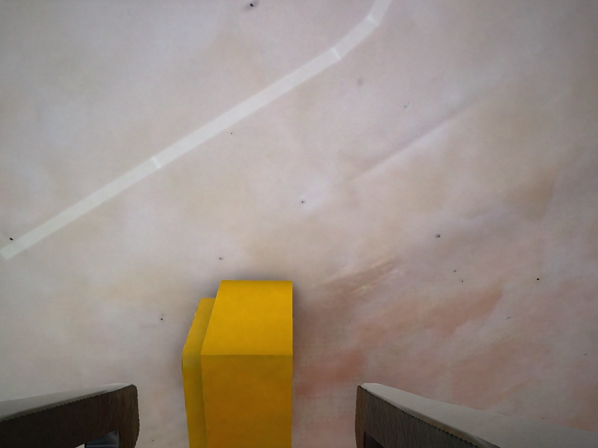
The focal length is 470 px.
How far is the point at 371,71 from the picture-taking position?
0.353 feet

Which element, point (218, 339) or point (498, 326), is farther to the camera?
point (498, 326)

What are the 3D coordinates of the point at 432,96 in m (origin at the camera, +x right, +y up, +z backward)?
(0.031, 0.030, -0.110)

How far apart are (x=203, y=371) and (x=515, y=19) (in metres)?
0.10

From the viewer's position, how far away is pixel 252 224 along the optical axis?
0.12m

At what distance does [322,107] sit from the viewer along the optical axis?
0.362ft

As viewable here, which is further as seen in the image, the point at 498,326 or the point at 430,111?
the point at 498,326

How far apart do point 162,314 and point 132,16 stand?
0.08 m

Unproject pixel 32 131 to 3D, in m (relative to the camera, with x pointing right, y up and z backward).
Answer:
(-0.063, 0.022, -0.111)

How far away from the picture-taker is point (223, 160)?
115 millimetres

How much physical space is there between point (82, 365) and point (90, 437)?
0.181ft

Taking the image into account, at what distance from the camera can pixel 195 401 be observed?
0.11 metres

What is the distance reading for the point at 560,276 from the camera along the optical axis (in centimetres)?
12.8

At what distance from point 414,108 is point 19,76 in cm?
9.1

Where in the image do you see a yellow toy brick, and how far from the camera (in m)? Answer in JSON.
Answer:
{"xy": [252, 357], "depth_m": 0.098}

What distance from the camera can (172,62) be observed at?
10.6 cm

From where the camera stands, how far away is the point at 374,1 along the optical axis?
102 millimetres
